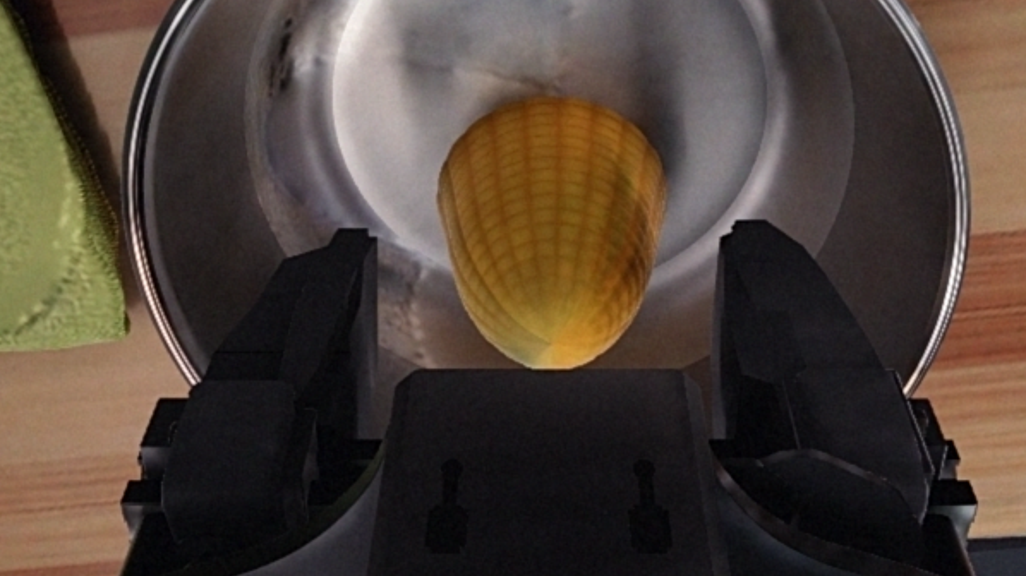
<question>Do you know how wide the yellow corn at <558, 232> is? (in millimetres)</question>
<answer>roughly 39 mm</answer>
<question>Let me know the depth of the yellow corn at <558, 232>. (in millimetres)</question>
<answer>It's roughly 182 mm from the lens.</answer>
